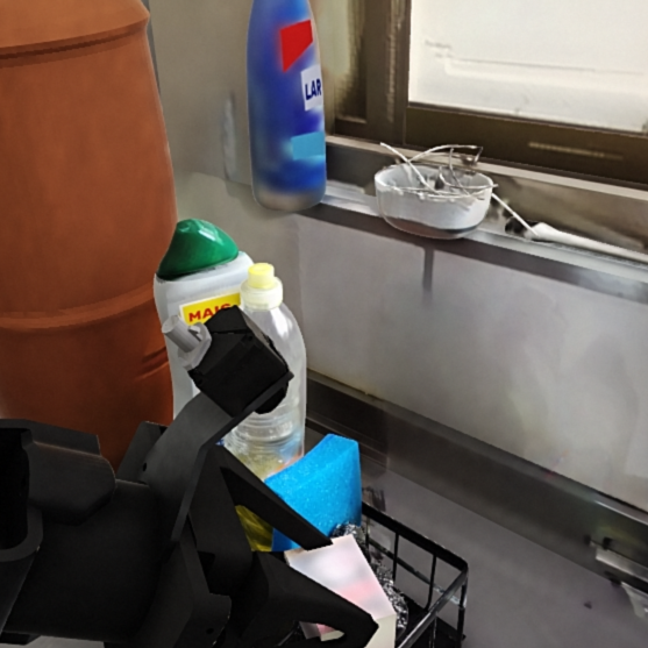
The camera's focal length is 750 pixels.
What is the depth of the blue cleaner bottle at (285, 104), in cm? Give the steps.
True span ≈ 6.3 cm
Edge pixels: (246, 106), (323, 103)
Apparent span = √((323 − 246)² + (106 − 103)²) = 77 px
Distance from the camera = focal length × true span ÷ apparent span = 750 × 6.3 ÷ 77 = 61.4 cm
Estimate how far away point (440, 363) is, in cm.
64.5
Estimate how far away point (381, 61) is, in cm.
64.5
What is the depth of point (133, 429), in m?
0.595
